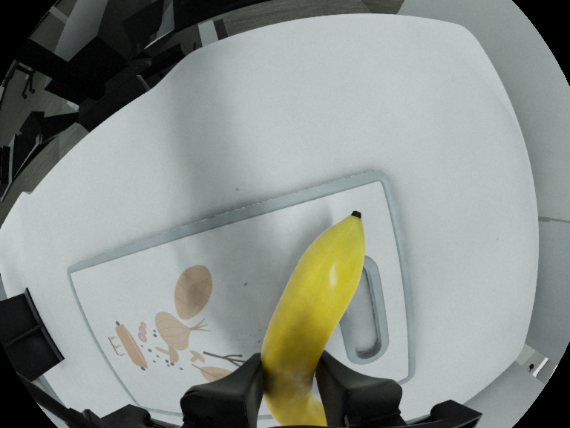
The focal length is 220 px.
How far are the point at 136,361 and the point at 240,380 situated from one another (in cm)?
19.3

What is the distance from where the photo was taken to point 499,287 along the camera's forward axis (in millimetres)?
161

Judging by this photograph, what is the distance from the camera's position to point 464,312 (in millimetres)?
163

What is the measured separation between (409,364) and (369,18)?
1.210 ft

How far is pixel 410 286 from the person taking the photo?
15.2cm

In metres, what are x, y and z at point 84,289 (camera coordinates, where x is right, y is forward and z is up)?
(-0.231, 0.161, -0.087)

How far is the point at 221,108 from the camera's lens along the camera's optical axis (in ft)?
0.531

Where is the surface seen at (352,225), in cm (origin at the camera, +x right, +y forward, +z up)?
(3.1, 9.6, -0.5)

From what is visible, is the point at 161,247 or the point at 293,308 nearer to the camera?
the point at 293,308

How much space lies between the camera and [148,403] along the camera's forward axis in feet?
0.542

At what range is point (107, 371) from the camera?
177 mm

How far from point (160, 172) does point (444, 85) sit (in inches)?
11.66

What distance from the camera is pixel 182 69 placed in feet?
0.529

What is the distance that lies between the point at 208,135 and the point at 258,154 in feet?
0.152

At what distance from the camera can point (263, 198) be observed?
164 mm

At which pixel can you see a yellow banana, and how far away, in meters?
[340, 273], 0.089 meters

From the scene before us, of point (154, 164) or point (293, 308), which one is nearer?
point (293, 308)
